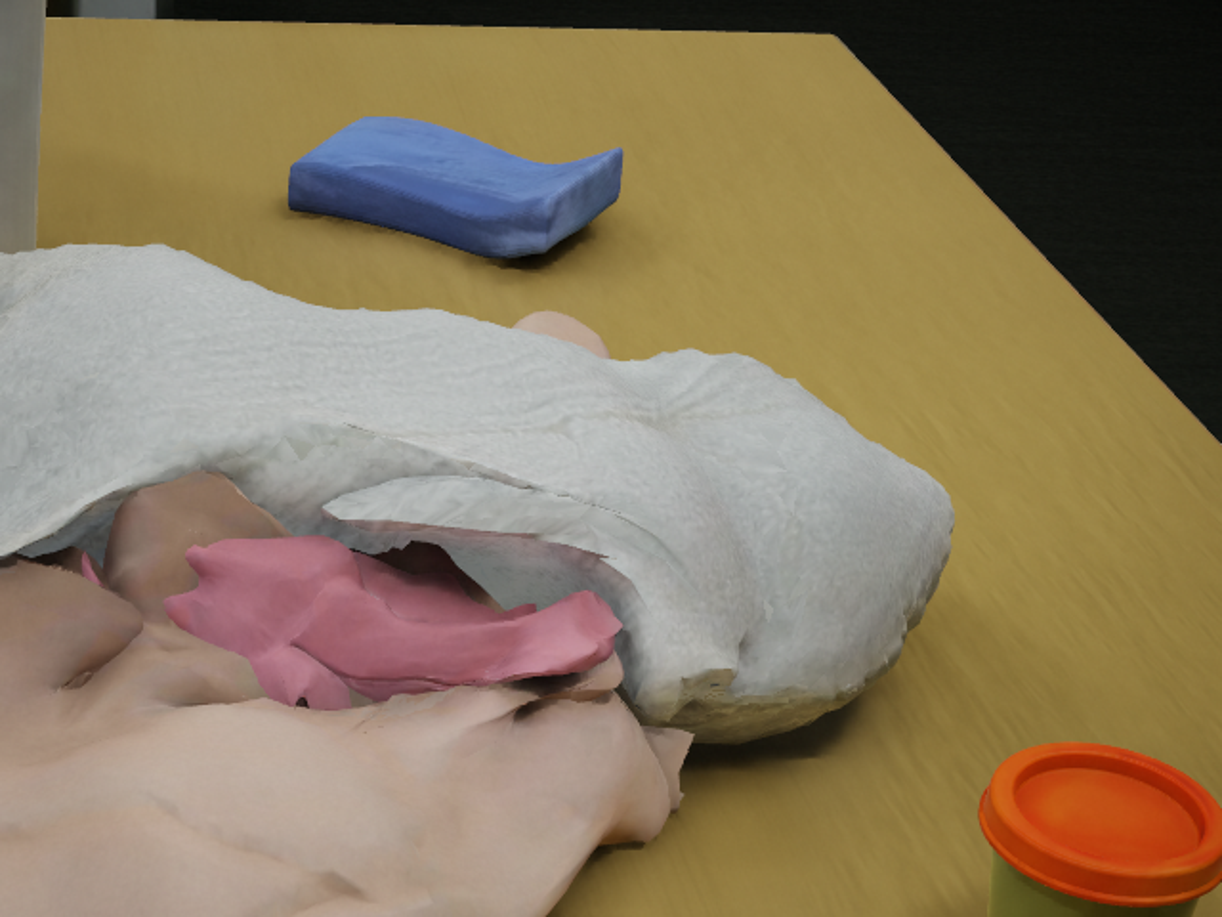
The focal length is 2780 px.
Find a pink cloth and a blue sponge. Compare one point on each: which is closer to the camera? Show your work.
Pink cloth: at (438, 640), depth ≈ 63.5 cm
Blue sponge: at (510, 203), depth ≈ 96.8 cm
Comparison: 63.5 < 96.8
Closer: pink cloth
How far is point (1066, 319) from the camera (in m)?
0.97
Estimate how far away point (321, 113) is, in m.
1.09
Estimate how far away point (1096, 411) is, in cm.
90.2
